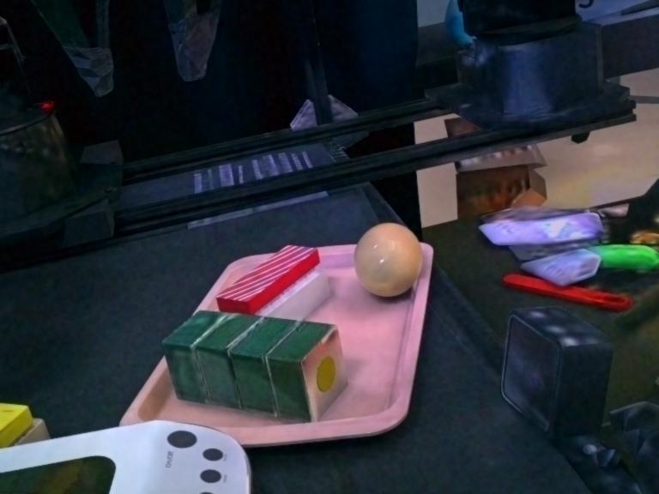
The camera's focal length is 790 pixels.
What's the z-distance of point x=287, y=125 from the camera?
That's 930 mm.

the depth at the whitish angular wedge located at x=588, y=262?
Around 988 mm.

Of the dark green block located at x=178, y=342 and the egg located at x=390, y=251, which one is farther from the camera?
The egg is further away.

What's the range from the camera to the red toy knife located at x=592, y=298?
I'd say 946 mm.

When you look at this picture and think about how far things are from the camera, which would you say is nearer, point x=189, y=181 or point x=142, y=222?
Going with point x=142, y=222.

